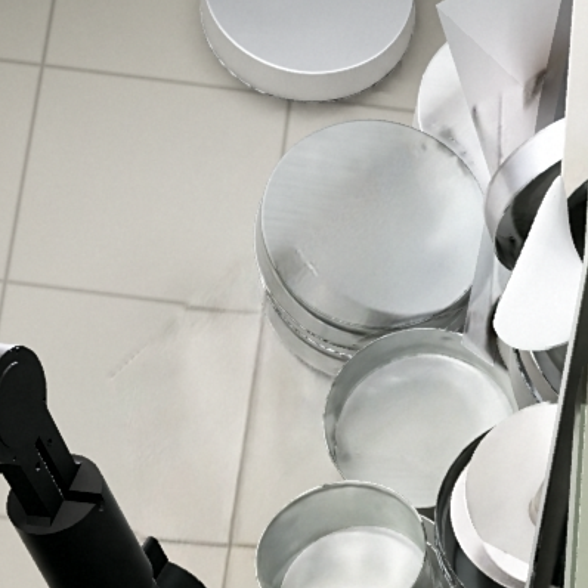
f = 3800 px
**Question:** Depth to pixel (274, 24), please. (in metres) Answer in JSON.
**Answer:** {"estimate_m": 4.61}

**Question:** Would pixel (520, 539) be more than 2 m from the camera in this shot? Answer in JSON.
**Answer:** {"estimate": true}

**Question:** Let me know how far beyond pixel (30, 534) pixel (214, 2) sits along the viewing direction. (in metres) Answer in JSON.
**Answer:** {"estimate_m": 1.60}

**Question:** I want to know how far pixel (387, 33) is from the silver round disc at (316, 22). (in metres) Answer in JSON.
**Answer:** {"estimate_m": 0.09}

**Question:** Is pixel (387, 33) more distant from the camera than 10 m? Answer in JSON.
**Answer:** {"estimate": false}

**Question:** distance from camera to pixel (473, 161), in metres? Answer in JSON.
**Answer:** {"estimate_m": 4.44}

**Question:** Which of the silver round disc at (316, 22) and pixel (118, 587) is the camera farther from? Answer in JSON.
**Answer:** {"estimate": "silver round disc at (316, 22)"}

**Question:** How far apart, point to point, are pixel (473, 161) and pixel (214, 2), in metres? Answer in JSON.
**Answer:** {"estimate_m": 0.41}

